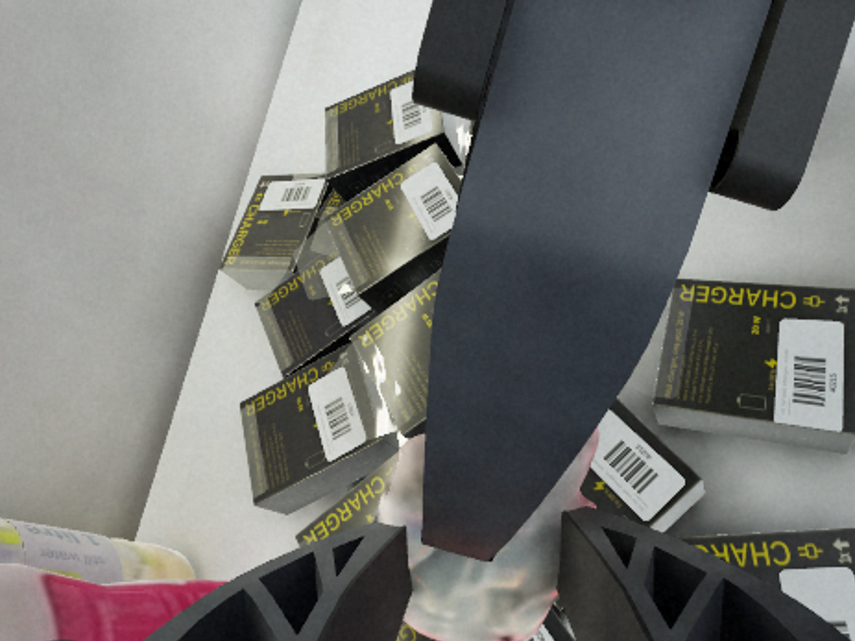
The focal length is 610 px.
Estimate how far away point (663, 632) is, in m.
0.07
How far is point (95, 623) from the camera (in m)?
0.23
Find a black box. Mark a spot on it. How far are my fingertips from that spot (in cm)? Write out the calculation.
Where the fingertips would meet: at (484, 534), depth: about 11.8 cm
Black box: at (804, 381), depth: about 28.4 cm
Forward = object depth - fingertip depth = 28.4 - 11.8 = 16.6 cm
Right of the fingertips: about 15.0 cm
Down from the fingertips: about -1.6 cm
Total distance = sqrt(forward^2 + right^2 + down^2) = sqrt(16.6^2 + 15.0^2 + (-1.6)^2) = 22.4 cm
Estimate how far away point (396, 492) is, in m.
0.11
